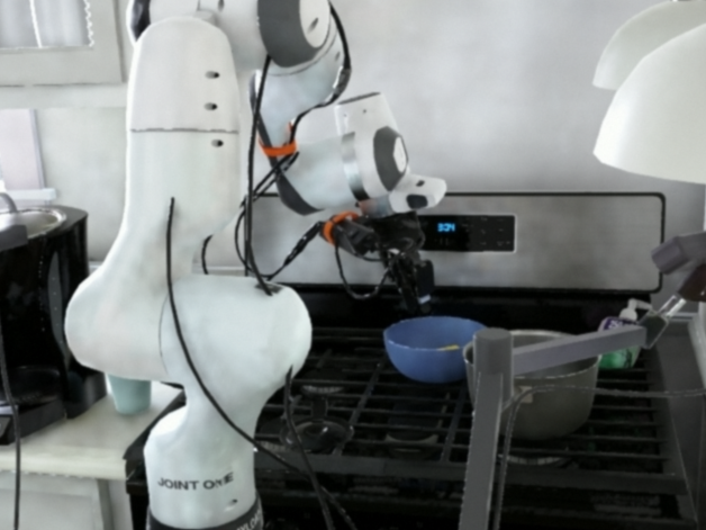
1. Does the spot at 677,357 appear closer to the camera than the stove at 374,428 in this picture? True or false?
false
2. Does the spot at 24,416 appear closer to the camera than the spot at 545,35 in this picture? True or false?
true
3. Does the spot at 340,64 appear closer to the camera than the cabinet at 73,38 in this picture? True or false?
true
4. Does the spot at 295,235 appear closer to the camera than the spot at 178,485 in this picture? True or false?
false
